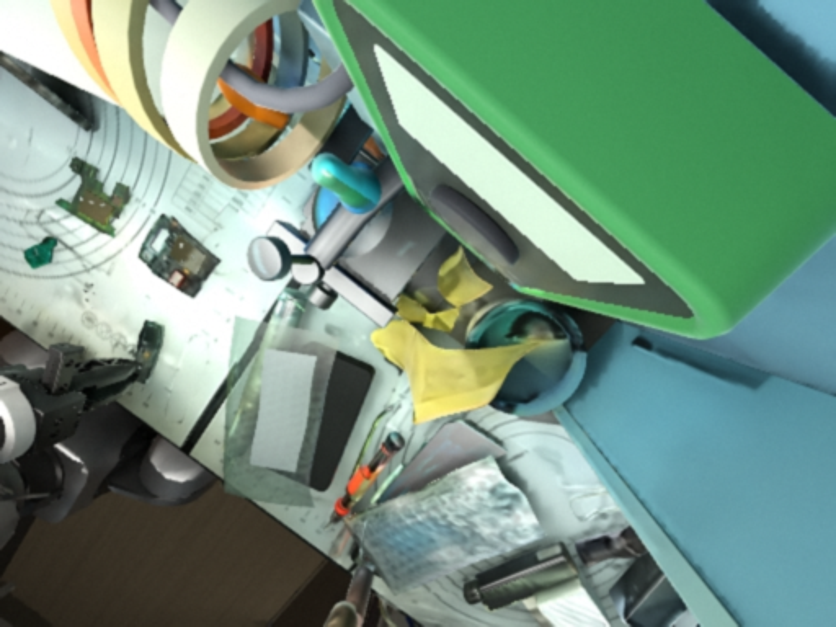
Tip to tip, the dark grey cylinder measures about 11 centimetres.
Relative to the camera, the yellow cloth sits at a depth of 23 centimetres.
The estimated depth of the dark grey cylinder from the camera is 31 centimetres.
